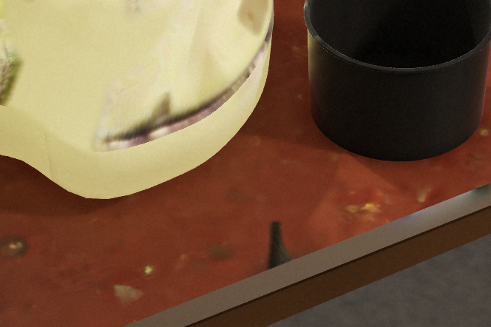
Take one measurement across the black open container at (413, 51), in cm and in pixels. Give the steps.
True size ≈ 10.4 cm
Edges: (308, 58), (489, 58)
Size in the image = 489 - 308 = 181 px
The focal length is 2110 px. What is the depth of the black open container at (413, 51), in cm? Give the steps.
Depth = focal length × true size / size in the image = 2110 × 10.4 / 181 = 121.2 cm
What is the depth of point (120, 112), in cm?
115.4
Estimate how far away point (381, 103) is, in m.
1.197
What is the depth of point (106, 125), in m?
1.147
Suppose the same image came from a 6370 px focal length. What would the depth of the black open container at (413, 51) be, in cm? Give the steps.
Depth = focal length × true size / size in the image = 6370 × 10.4 / 181 = 366.0 cm
